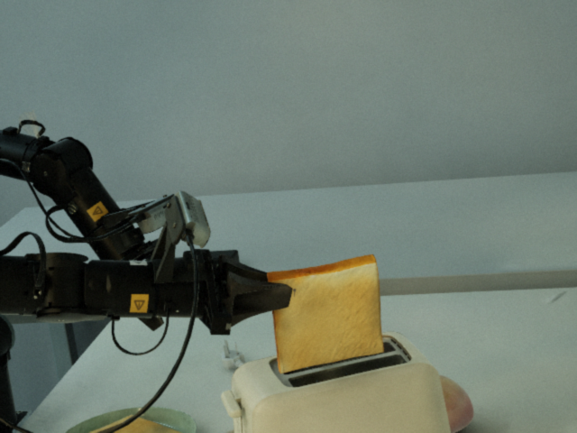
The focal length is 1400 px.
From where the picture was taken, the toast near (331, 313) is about 4.8 feet away.
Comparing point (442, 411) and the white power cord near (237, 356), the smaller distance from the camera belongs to point (442, 411).
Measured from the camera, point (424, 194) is 8.8 feet away.
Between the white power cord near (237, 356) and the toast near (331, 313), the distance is 1.9 feet.
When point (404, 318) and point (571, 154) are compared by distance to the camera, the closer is point (404, 318).
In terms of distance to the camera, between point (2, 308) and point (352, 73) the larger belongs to point (352, 73).
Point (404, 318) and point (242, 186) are 2.6 feet apart.
